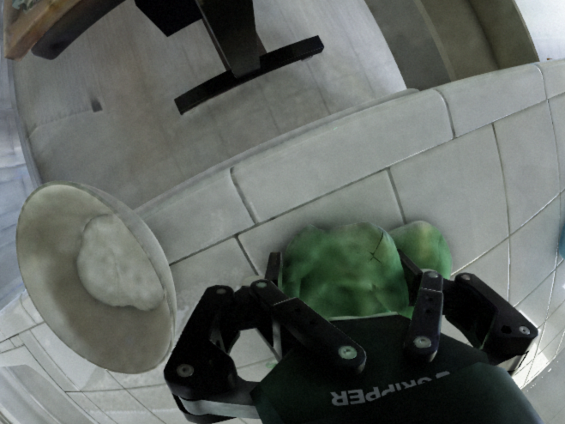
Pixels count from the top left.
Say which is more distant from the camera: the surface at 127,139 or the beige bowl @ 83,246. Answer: The surface at 127,139.
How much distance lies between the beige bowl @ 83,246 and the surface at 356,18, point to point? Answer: Around 126.4 centimetres.
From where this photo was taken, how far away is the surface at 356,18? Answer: Around 89.7 centimetres.
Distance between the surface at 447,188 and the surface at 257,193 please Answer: Around 14.0 centimetres.
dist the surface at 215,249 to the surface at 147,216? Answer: Around 5.4 centimetres.
